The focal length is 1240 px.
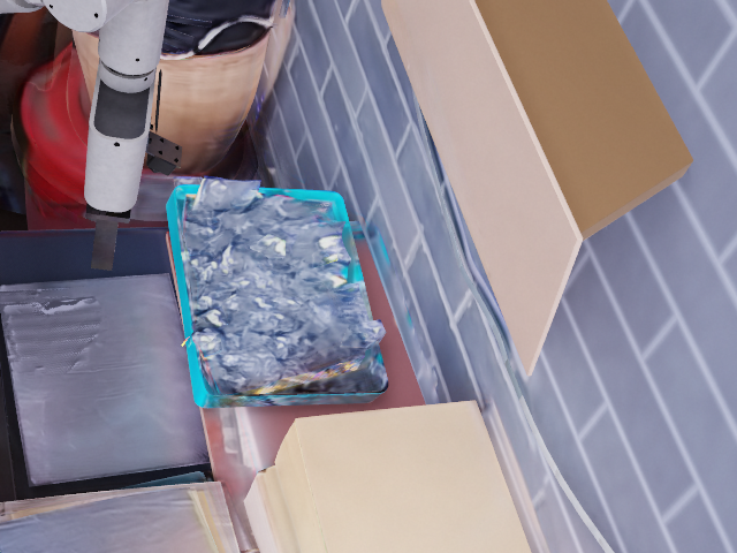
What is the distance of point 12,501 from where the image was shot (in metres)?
1.199

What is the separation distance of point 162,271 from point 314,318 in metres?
0.201

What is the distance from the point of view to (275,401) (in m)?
1.344

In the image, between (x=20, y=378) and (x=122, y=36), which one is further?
(x=20, y=378)

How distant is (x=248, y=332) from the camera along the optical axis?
1374mm

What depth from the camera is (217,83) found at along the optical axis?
1690 mm

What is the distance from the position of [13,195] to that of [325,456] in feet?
3.848

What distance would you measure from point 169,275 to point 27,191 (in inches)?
24.56

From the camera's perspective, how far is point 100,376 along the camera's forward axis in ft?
4.433

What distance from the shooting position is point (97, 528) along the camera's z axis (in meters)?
1.195

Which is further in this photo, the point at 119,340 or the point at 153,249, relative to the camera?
the point at 153,249

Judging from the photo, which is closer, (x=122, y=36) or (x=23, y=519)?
(x=122, y=36)

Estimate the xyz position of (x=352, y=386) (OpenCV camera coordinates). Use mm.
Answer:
(-18, 124, 1401)

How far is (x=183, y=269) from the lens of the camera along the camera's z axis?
1406mm

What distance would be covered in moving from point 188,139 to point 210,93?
0.119m

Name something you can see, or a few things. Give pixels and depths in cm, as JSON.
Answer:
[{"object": "crumpled grey scraps", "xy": [281, 357], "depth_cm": 136.8}, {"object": "cyan tray", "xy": [350, 388], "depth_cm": 139.8}, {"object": "cable", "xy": [606, 547], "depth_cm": 107.3}]

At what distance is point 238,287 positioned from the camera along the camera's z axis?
1404 millimetres

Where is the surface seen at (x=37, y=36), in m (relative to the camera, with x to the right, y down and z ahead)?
(-0.499, -0.362, 1.874)
